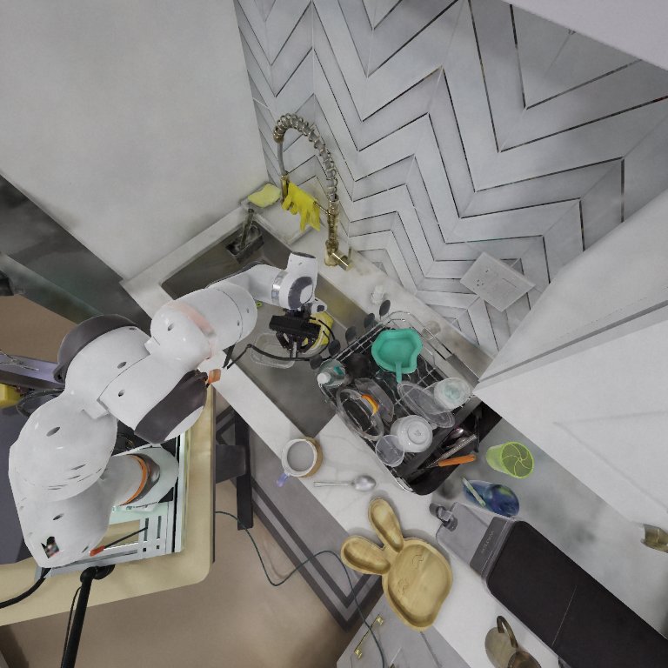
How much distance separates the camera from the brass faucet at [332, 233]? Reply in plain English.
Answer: The brass faucet at [332, 233] sits 82.3 centimeters from the camera.
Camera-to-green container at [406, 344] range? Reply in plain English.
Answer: The green container at [406, 344] is at a depth of 78.0 centimeters.
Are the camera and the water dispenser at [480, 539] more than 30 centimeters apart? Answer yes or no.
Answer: Yes.
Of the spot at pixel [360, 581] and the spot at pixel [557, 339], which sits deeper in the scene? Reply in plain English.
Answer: Of the pair the spot at pixel [360, 581] and the spot at pixel [557, 339], the one farther out is the spot at pixel [360, 581].
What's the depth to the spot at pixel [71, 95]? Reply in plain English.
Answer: The estimated depth of the spot at pixel [71, 95] from the camera is 55.0 centimeters.
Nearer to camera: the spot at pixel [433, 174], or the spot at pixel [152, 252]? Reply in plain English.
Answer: In this photo, of the spot at pixel [433, 174] and the spot at pixel [152, 252], the one closer to the camera is the spot at pixel [433, 174].
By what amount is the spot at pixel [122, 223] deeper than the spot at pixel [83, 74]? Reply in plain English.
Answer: Taking the spot at pixel [83, 74] as the reference, the spot at pixel [122, 223] is farther away by 23.4 centimeters.
